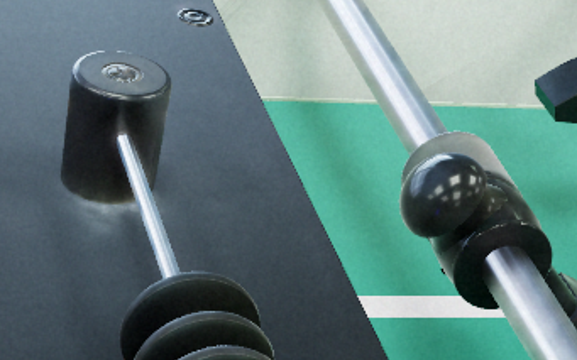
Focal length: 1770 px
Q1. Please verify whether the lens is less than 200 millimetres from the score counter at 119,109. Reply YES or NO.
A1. NO

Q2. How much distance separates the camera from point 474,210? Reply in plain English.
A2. Close to 548 millimetres.

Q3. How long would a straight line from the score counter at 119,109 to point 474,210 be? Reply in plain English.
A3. roughly 141 millimetres

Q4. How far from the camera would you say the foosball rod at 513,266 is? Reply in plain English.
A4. About 543 millimetres.

